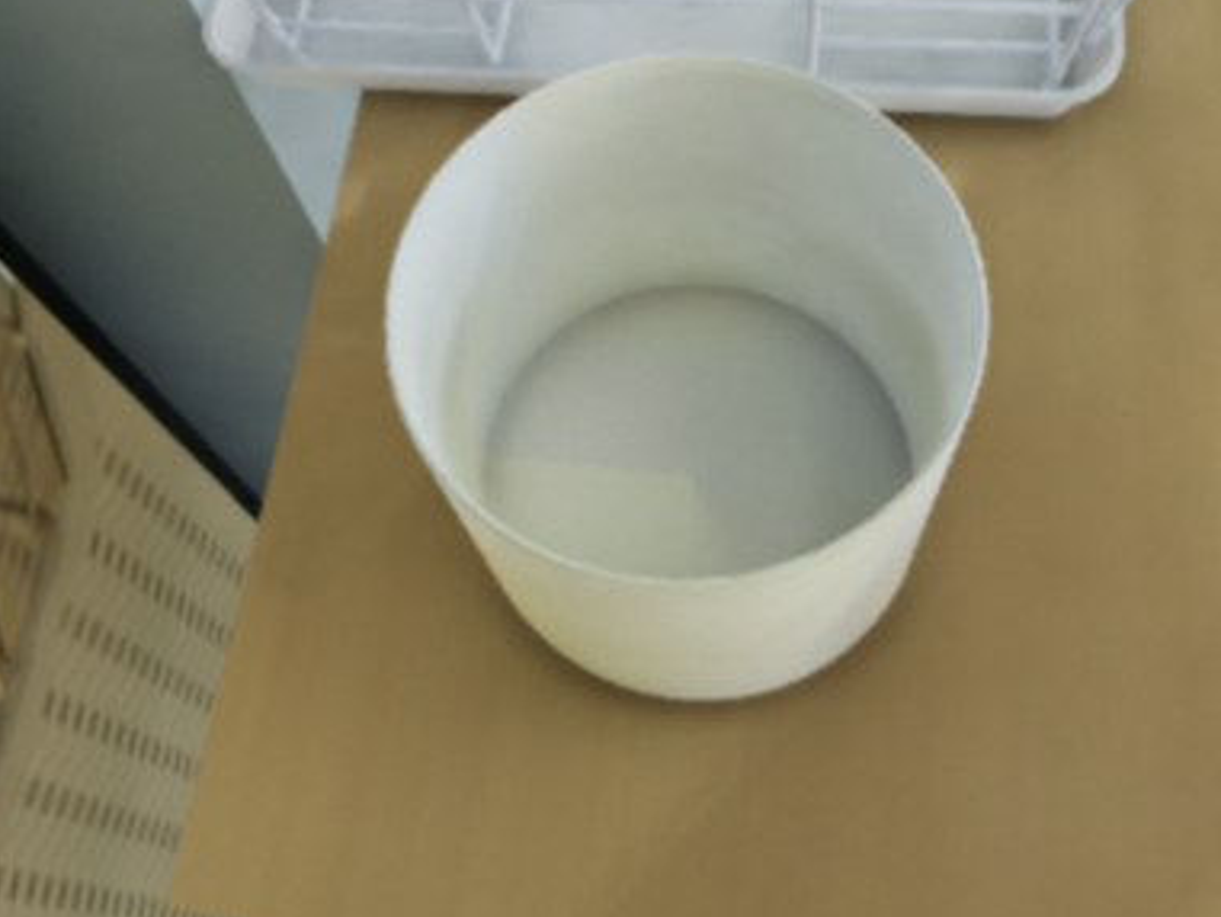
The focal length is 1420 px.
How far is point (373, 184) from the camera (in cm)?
49.2
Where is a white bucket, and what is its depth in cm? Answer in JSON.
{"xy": [681, 431], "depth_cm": 42.6}
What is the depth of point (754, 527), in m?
0.41
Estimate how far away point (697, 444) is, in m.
0.42
